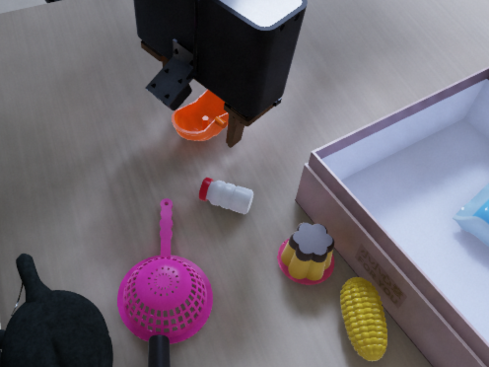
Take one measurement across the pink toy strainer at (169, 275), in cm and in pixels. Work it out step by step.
Physical size ≈ 6.7 cm
Endpoints: (140, 261), (212, 297)
Apparent size = √((212 - 140)² + (297 - 261)²) = 80 px
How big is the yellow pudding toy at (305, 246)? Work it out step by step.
Physical size ≈ 5.0 cm
Endpoints: (305, 222), (305, 283)
Apparent size = 283 - 222 = 61 px
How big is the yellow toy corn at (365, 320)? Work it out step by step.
Physical size ≈ 6.2 cm
Endpoints: (354, 277), (375, 360)
Apparent size = √((375 - 354)² + (360 - 277)²) = 86 px
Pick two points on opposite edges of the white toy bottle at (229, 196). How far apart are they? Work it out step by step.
Physical size ≈ 4.5 cm
Endpoints: (200, 187), (251, 203)
Apparent size = √((251 - 200)² + (203 - 187)²) = 53 px
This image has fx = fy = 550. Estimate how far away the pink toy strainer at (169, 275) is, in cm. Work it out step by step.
Depth = focal length · physical size / apparent size = 550 · 6.7 / 80 = 46.1 cm
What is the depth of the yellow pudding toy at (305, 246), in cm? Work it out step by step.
Depth = focal length · physical size / apparent size = 550 · 5.0 / 61 = 45.1 cm
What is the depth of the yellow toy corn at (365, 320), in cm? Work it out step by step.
Depth = focal length · physical size / apparent size = 550 · 6.2 / 86 = 39.7 cm
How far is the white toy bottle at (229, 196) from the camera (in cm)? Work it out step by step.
Depth = focal length · physical size / apparent size = 550 · 4.5 / 53 = 46.7 cm
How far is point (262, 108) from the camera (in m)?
0.427
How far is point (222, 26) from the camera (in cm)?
38.3
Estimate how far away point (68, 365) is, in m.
0.352
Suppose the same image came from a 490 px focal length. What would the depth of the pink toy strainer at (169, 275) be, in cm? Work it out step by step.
Depth = focal length · physical size / apparent size = 490 · 6.7 / 80 = 41.0 cm
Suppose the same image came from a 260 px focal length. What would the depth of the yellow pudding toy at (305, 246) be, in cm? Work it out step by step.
Depth = focal length · physical size / apparent size = 260 · 5.0 / 61 = 21.3 cm
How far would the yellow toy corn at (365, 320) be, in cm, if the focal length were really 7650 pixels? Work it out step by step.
Depth = focal length · physical size / apparent size = 7650 · 6.2 / 86 = 551.5 cm
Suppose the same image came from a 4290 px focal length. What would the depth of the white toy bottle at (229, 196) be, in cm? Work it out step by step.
Depth = focal length · physical size / apparent size = 4290 · 4.5 / 53 = 364.2 cm
